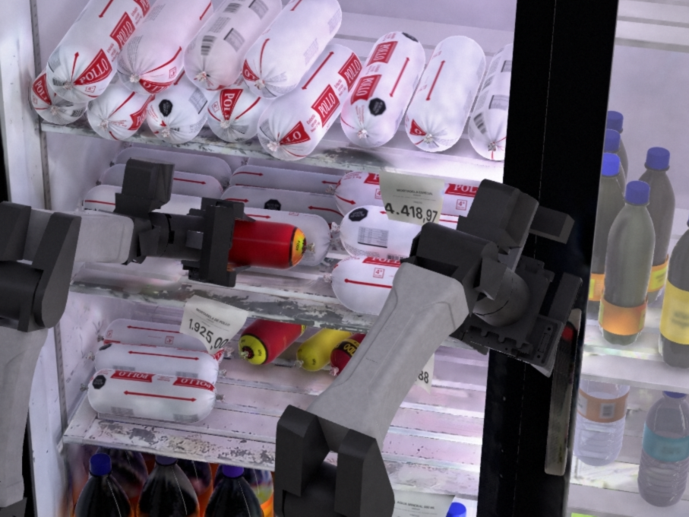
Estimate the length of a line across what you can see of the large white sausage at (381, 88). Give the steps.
True size ~ 7.3 cm
Opposite edges: (357, 76), (409, 102)
Apparent size = sqrt((409 - 357)**2 + (102 - 76)**2) = 58 px
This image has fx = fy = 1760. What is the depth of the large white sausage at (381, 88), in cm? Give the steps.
Depth = focal length * true size / apparent size = 1760 * 7.3 / 58 = 221.5 cm
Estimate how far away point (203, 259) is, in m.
2.166
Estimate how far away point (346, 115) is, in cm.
218.5
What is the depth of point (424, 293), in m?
1.596
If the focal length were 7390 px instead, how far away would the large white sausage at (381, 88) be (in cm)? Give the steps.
Depth = focal length * true size / apparent size = 7390 * 7.3 / 58 = 930.1 cm
